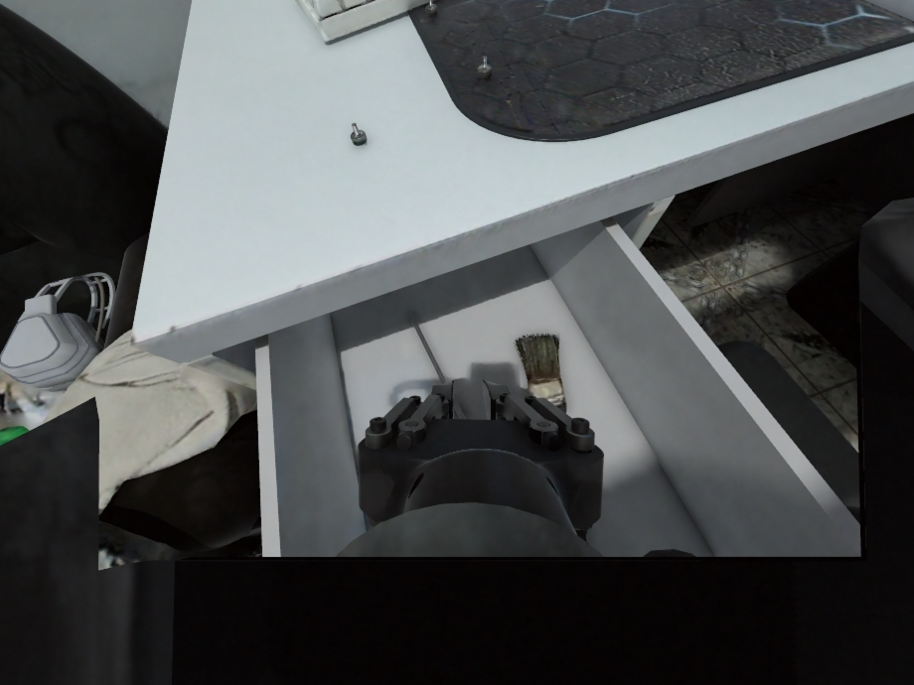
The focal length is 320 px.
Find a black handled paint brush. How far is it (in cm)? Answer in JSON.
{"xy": [537, 354], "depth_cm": 32.8}
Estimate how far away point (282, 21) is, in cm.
34.3
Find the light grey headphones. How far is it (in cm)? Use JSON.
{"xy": [60, 352], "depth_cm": 41.9}
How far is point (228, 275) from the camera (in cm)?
18.8
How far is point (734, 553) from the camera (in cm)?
22.5
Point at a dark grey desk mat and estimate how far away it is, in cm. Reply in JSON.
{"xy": [679, 55], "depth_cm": 23.3}
